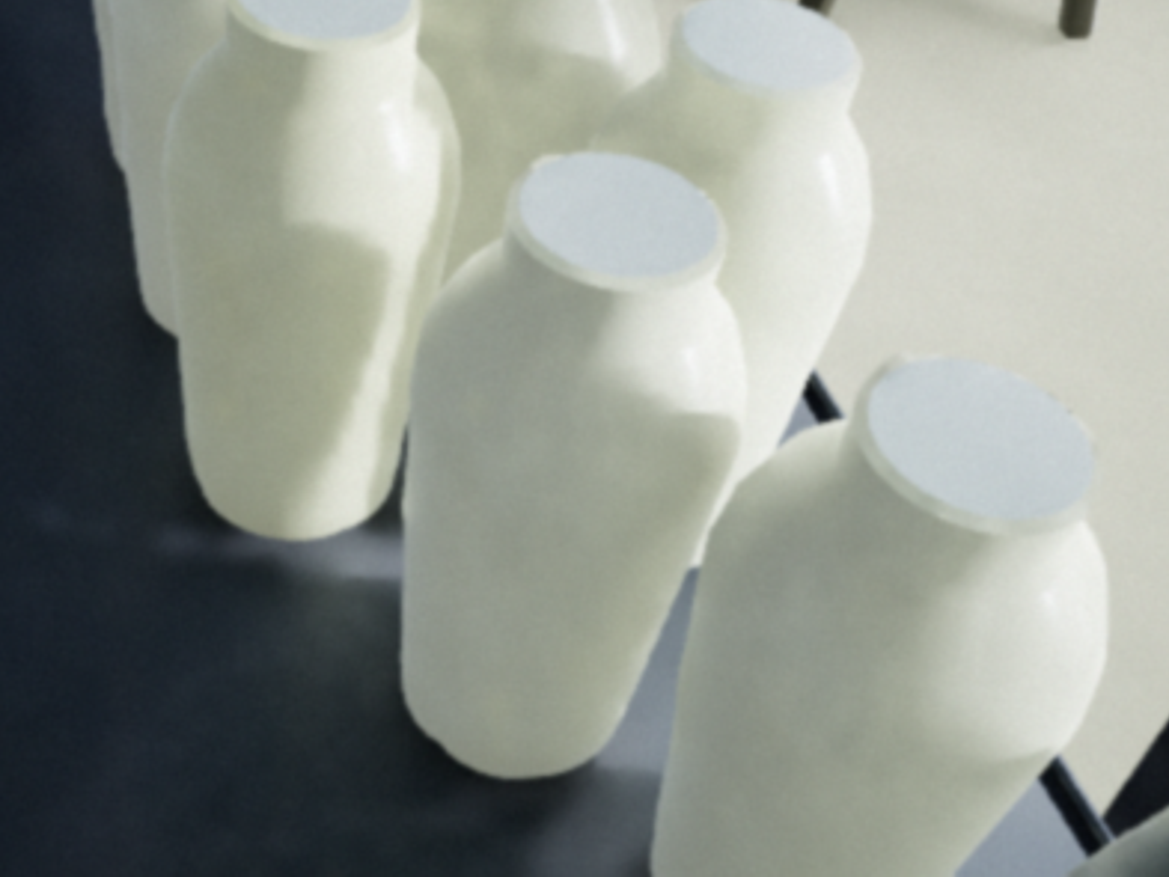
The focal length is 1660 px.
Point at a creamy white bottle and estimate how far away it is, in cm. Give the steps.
Position in the image: (638, 396)
Edges: (407, 455), (728, 477)
Size in the image = sqrt((728 - 407)**2 + (477 - 455)**2) = 322 px
Actual size ~ 6.4 cm
Depth = focal length * actual size / size in the image = 1660 * 6.4 / 322 = 33.0 cm
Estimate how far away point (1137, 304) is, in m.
1.65
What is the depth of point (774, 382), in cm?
38.2
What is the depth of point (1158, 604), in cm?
135.8
